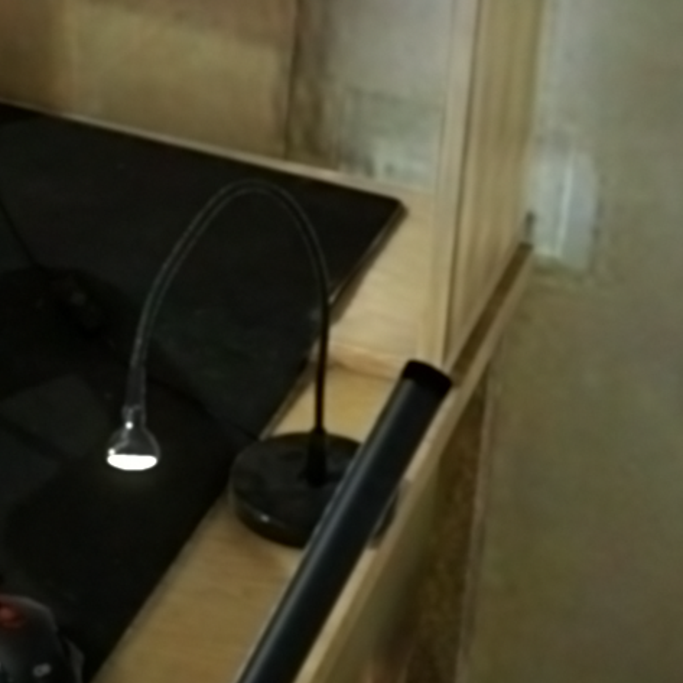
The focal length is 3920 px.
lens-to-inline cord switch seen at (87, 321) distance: 295 centimetres
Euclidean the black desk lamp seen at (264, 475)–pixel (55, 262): 31 centimetres
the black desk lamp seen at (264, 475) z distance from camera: 280 centimetres
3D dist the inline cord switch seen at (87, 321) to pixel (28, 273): 8 centimetres
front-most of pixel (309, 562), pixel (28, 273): Pixel (309, 562)
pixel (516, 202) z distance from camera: 308 centimetres
